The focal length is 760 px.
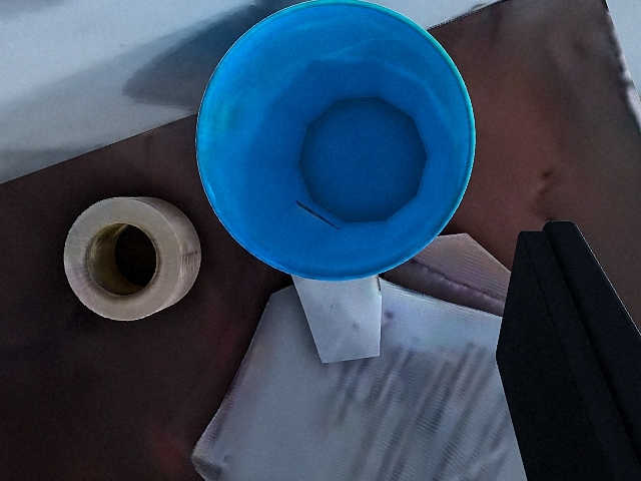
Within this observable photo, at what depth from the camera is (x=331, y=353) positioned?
289 millimetres

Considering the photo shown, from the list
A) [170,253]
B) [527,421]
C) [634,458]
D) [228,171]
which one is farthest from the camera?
[170,253]

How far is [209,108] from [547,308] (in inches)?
5.54

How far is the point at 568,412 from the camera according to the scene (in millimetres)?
76

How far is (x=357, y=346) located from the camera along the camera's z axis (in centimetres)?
28.6

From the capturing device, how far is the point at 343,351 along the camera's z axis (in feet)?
0.944

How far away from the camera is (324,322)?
286mm

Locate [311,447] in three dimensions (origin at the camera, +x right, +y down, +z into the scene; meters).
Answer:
(-0.003, 0.081, 0.299)

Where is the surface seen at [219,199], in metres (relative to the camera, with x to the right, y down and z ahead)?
(-0.027, -0.011, 0.207)

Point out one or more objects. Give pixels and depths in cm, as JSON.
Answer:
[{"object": "tape roll", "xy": [94, 224], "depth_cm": 28.4}, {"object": "blue plastic cup", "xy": [377, 123], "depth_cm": 28.9}]

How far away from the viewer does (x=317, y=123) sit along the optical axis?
0.292m

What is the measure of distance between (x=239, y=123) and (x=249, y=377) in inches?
4.66

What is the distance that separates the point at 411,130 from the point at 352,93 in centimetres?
2.6

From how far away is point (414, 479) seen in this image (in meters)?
0.289

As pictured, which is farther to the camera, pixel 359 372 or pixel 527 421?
pixel 359 372

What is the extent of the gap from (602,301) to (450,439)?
218 millimetres

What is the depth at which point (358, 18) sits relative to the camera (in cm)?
20.5

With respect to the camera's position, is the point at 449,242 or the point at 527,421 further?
the point at 449,242
